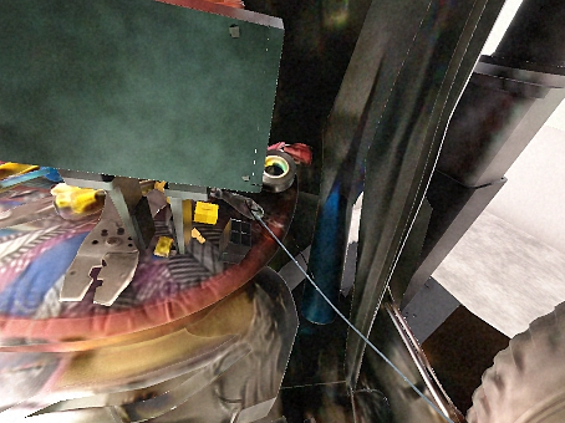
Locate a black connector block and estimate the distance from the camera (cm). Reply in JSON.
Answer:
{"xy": [228, 253], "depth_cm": 21.8}

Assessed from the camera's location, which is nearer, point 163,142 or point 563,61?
point 163,142

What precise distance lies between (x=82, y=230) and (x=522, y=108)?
59.5 centimetres

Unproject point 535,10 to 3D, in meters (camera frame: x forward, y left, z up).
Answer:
(0.346, -0.359, 0.283)

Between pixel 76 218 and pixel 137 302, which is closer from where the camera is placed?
pixel 137 302

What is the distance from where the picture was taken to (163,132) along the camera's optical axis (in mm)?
122

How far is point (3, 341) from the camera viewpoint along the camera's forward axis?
16.4 centimetres

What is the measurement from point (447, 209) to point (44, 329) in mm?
602

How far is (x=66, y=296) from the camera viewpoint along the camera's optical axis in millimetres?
159

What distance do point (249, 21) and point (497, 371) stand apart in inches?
16.05

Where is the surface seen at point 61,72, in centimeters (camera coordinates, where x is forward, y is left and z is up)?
(10.3, 9.3, 5.8)

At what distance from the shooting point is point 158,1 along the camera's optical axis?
0.293ft

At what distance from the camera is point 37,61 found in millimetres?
101

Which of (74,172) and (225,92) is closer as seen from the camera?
(225,92)

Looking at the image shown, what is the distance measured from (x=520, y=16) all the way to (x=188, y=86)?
0.527 m

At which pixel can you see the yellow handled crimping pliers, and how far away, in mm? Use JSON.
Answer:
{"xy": [117, 237], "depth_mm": 200}

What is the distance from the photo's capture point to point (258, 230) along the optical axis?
0.909 feet

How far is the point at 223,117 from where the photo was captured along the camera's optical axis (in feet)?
0.387

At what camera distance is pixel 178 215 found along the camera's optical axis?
17.4cm

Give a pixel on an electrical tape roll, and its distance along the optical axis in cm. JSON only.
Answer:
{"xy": [279, 157], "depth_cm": 34.0}
